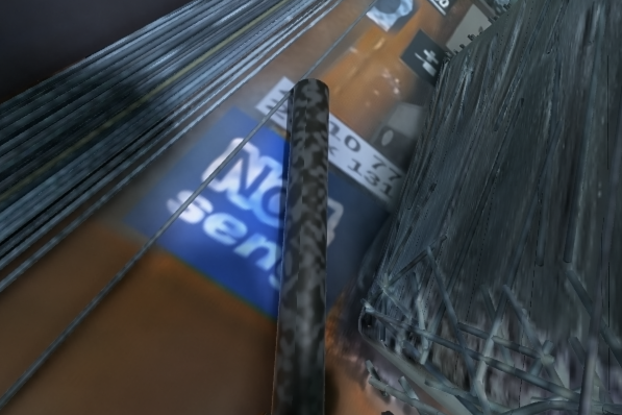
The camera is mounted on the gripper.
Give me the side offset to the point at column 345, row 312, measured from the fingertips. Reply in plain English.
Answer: 6 millimetres to the right or so.
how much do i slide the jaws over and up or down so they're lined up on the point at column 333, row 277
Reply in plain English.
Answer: Move 1 millimetre to the right and 6 millimetres up.
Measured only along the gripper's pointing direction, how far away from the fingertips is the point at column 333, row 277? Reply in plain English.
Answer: 56 millimetres forward.
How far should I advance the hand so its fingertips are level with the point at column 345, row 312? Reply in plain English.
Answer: Approx. 48 millimetres.
